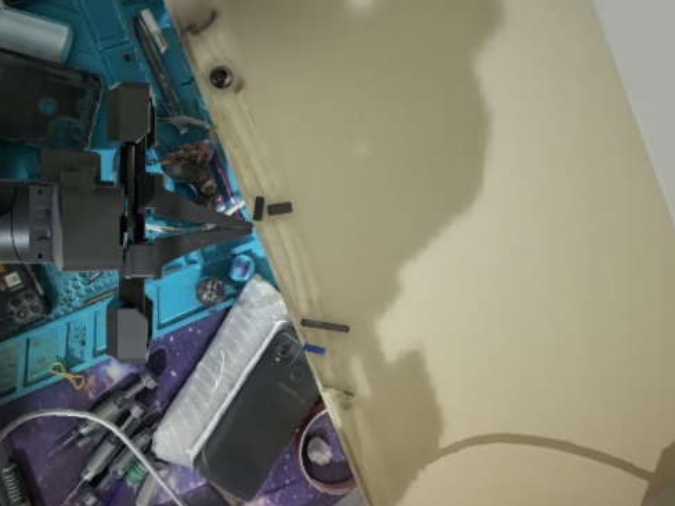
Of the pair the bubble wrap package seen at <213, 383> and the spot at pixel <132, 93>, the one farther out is the bubble wrap package seen at <213, 383>.
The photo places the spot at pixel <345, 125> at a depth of 10.3 in.
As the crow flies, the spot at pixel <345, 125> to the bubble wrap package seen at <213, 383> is 10.6 in.
